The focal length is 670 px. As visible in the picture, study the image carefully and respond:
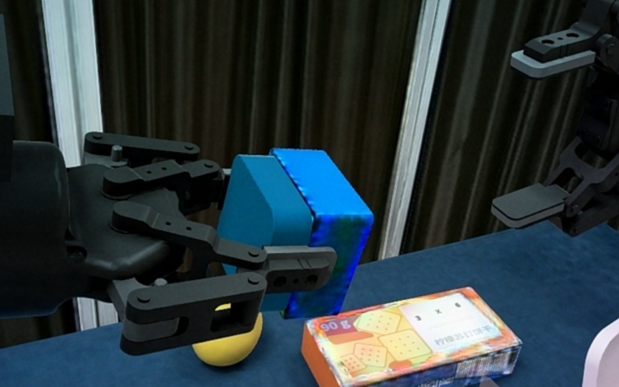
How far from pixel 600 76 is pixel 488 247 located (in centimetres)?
55.5

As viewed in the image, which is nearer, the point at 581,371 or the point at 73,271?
the point at 73,271

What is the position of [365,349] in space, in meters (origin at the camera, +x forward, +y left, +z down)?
(0.655, -0.055, 0.153)

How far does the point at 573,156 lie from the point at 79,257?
0.953ft

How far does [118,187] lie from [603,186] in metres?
0.272

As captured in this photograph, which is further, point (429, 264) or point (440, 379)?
point (429, 264)

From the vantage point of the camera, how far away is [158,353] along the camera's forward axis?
0.686 m

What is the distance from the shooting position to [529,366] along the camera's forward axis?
2.363 ft

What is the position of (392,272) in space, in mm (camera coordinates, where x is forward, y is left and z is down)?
(839, -103, 99)

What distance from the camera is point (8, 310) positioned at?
0.267 m

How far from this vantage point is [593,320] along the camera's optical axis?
796mm

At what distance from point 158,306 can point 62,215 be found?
5.3cm

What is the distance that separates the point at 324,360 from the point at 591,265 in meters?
0.443

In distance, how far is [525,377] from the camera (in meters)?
0.705

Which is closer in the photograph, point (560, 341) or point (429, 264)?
point (560, 341)

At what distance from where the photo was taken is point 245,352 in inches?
26.02

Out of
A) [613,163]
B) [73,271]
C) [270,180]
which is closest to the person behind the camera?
[73,271]

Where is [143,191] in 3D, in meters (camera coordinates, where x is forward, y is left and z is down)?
(0.316, 0.078, -0.001)

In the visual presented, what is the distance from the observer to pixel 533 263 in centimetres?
88.4

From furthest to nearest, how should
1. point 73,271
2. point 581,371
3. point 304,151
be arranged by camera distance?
1. point 581,371
2. point 304,151
3. point 73,271

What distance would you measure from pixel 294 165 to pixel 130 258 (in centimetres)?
10.3

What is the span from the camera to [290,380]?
67.1cm

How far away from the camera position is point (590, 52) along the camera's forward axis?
0.338 metres
